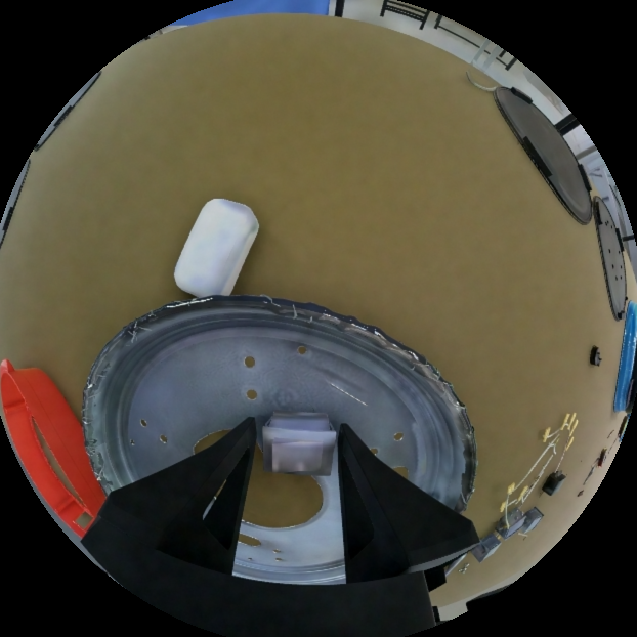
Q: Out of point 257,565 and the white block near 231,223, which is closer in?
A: the white block near 231,223
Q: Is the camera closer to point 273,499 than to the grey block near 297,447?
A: no
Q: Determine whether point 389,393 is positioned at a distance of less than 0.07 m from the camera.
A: no
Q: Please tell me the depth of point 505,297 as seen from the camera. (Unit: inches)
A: 4.4 in
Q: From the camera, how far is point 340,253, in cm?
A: 10.7 cm
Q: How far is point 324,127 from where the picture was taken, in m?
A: 0.104 m
